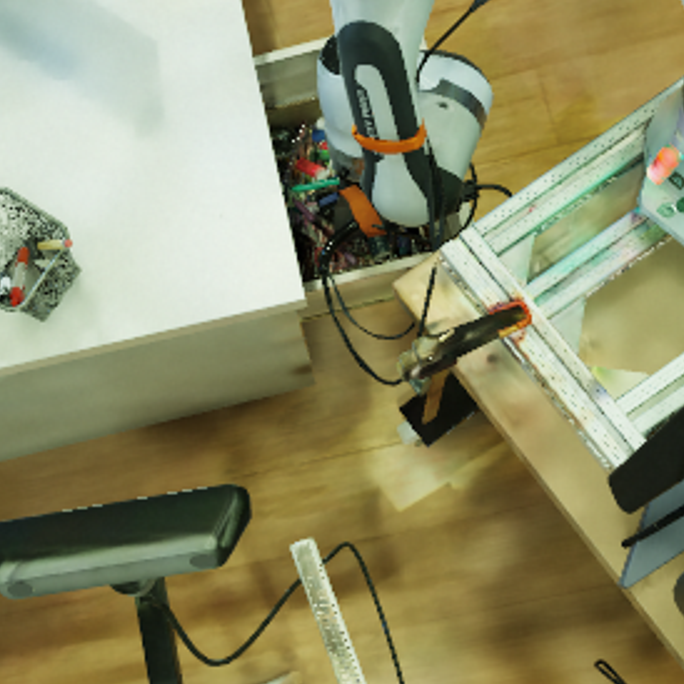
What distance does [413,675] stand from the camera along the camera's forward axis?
1.852m

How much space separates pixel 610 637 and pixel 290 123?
88.1 centimetres

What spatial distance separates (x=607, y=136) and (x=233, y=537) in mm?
612

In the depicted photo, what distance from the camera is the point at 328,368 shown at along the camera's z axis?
1.966 meters

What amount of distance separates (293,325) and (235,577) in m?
0.519

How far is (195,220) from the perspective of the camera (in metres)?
1.256

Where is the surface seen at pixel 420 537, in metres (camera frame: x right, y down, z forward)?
(0.117, 0.299, 1.899)

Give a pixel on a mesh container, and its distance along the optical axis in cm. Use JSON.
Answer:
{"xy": [66, 280], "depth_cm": 124.5}

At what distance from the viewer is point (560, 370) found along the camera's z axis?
112.9 cm

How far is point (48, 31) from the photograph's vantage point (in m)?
1.313

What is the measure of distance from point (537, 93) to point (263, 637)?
3.181ft

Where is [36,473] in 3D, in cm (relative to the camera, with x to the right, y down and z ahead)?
(-49.3, 21.1, 194.8)

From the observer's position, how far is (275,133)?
5.324ft

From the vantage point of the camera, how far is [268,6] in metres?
2.114

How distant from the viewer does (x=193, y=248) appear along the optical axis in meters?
1.249
